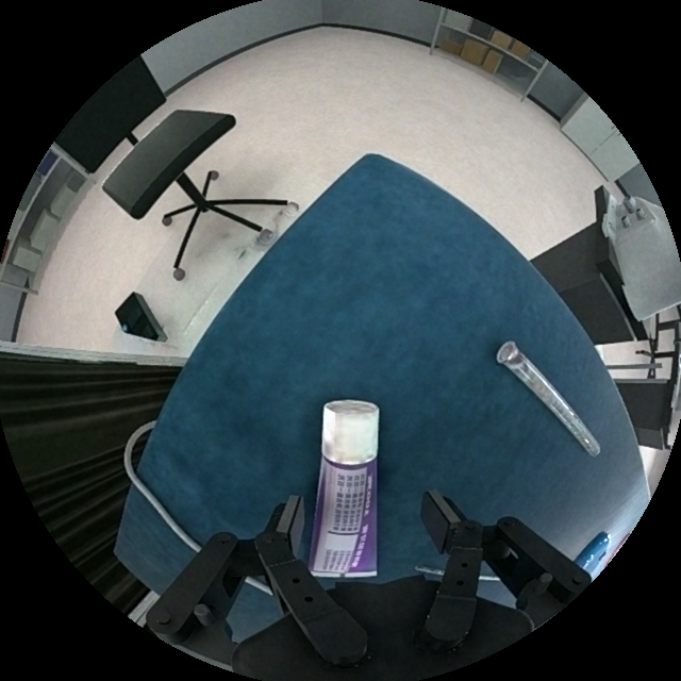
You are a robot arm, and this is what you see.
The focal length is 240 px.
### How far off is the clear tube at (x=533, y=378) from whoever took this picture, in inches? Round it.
roughly 5 in

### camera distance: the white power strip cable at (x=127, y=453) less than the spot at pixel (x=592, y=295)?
yep

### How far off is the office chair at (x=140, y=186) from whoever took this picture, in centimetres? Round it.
roughly 44 cm

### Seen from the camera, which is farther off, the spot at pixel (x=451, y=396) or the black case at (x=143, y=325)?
the black case at (x=143, y=325)

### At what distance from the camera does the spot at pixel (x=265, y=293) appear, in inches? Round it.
roughly 6 in

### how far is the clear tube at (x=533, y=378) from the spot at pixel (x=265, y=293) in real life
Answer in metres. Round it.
roughly 0.21 m

